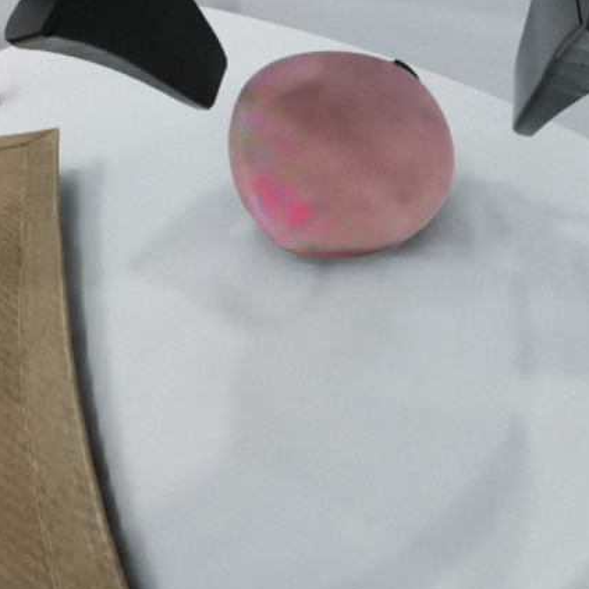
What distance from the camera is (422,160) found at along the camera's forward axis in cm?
10.3

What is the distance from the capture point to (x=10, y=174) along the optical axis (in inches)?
5.76

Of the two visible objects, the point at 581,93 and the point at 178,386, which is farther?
the point at 178,386

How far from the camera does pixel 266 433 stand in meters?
0.09

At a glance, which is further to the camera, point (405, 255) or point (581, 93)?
point (405, 255)

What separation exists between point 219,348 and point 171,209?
7.0 centimetres

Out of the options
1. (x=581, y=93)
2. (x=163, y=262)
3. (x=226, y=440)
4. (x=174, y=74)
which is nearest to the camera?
(x=581, y=93)

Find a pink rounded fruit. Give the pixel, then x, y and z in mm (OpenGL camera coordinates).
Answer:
(361, 142), at (16, 36, -99)

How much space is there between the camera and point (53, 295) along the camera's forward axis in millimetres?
111

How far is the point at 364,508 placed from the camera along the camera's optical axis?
0.08 m

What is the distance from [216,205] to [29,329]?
0.261ft

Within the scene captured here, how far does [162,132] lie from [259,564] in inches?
7.85

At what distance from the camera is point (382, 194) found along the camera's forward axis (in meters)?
0.10

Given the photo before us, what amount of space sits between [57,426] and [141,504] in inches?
1.00

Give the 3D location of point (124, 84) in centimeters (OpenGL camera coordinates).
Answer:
(-12.9, 15.5, -28.3)

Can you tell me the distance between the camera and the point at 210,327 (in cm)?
11.5

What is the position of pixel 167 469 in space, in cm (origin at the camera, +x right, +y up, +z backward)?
(-2.7, -3.9, -8.8)

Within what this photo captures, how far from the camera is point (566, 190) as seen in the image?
0.454 ft
